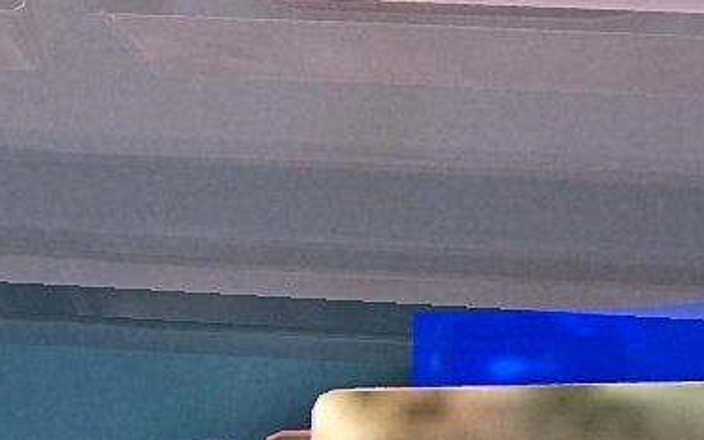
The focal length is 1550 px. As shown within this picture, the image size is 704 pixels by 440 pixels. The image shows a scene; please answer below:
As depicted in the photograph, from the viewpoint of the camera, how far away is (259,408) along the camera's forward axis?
0.117 metres

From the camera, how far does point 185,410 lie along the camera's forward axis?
117mm

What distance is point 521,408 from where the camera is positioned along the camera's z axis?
99mm

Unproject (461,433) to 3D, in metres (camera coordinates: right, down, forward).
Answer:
(0.007, 0.014, 0.098)

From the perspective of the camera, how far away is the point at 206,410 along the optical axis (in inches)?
4.61

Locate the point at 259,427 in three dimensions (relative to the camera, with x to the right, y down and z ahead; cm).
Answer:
(-0.7, 1.6, 11.6)

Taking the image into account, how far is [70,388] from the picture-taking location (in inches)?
4.70

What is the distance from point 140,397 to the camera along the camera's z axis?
0.118 m

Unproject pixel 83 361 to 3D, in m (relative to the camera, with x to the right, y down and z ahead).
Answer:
(-0.020, 0.011, 0.120)

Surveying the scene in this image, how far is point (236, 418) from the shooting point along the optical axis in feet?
0.382

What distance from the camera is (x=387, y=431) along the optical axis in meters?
0.099

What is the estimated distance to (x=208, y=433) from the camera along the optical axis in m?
0.116
